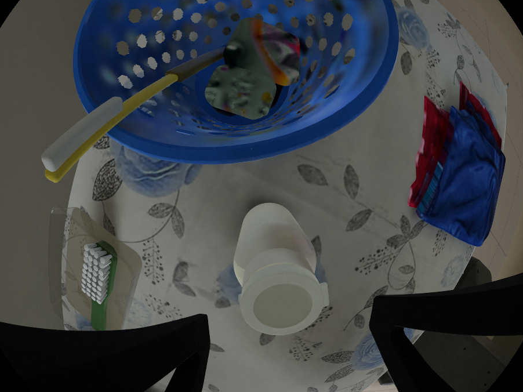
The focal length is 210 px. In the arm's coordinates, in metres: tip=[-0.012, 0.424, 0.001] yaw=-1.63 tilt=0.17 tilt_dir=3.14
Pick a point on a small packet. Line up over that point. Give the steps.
Small packet: pixel (259, 36)
Spot straight below the gripper: (291, 313)
Gap right in the image ≈ -0.012 m
Gap up in the image ≈ 0.144 m
Image right, in the arm's axes = (cos(yaw), sin(yaw)) = (cos(-1.63), sin(-1.63)) = (-0.059, -0.998)
Image up, in the arm's axes = (-sin(yaw), cos(yaw)) = (0.998, -0.059)
Move = gap right × image right + gap up × image up = -0.012 × (-0.059, -0.998) + 0.144 × (0.998, -0.059) = (0.144, 0.003) m
Goal = tip + move = (-0.012, 0.424) + (0.144, 0.003) = (0.132, 0.427) m
Length of the move = √(0.144² + 0.003²) = 0.144 m
Lined up before the move (within 0.02 m)? 0.144 ≥ 0.02, so no
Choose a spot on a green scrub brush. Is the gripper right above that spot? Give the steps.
Green scrub brush: pixel (106, 267)
Spot straight below the gripper: (291, 313)
Gap right in the image ≈ -0.158 m
Gap up in the image ≈ -0.037 m (measured parallel to the ground, though from here the point appears above the landing spot)
Image right, in the arm's axes = (cos(yaw), sin(yaw)) = (cos(-1.63), sin(-1.63)) = (-0.059, -0.998)
Image up, in the arm's axes = (-sin(yaw), cos(yaw)) = (0.998, -0.059)
Move = gap right × image right + gap up × image up = -0.158 × (-0.059, -0.998) + (-0.037) × (0.998, -0.059) = (-0.028, 0.160) m
Goal = tip + move = (-0.012, 0.424) + (-0.028, 0.160) = (-0.040, 0.584) m
Length of the move = √((-0.028)² + 0.160²) = 0.162 m
Lined up (within 0.02 m)? 0.162 ≥ 0.02, so no
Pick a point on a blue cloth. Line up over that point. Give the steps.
Blue cloth: pixel (482, 161)
Spot straight below the gripper: (291, 313)
Gap right in the image ≈ 0.247 m
Gap up in the image ≈ 0.070 m
Image right, in the arm's axes = (cos(yaw), sin(yaw)) = (cos(-1.63), sin(-1.63)) = (-0.059, -0.998)
Image up, in the arm's axes = (-sin(yaw), cos(yaw)) = (0.998, -0.059)
Move = gap right × image right + gap up × image up = 0.247 × (-0.059, -0.998) + 0.070 × (0.998, -0.059) = (0.055, -0.251) m
Goal = tip + move = (-0.012, 0.424) + (0.055, -0.251) = (0.043, 0.173) m
Length of the move = √(0.055² + (-0.251)²) = 0.257 m
Lined up before the move (within 0.02 m)? 0.257 ≥ 0.02, so no
